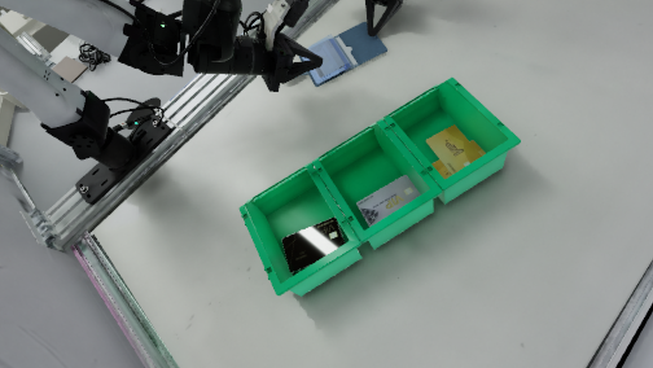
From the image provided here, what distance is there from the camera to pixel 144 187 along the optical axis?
696 millimetres

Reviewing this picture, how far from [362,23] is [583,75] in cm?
41.5

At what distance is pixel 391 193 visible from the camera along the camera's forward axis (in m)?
0.520

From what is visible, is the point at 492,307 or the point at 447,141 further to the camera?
the point at 447,141

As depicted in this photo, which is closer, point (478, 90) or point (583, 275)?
point (583, 275)

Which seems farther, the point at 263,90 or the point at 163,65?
the point at 263,90

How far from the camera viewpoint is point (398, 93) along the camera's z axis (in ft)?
2.067

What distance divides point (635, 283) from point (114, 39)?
701mm

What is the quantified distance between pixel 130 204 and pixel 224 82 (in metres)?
0.301

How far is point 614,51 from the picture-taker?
54.9 centimetres

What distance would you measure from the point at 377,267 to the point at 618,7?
1.994 feet

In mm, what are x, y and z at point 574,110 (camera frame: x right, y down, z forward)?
(378, -112, 524)

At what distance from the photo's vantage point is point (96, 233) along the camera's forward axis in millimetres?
677

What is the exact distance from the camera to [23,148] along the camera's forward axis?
0.842 metres

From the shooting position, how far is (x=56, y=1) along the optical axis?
1.382 feet

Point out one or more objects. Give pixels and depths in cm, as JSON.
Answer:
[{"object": "blue card holder", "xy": [343, 56], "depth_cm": 68.6}, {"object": "green bin", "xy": [268, 224], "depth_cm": 57.8}]

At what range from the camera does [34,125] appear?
0.872 m

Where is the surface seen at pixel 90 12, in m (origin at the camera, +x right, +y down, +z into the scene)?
(-0.280, -0.205, 0.437)
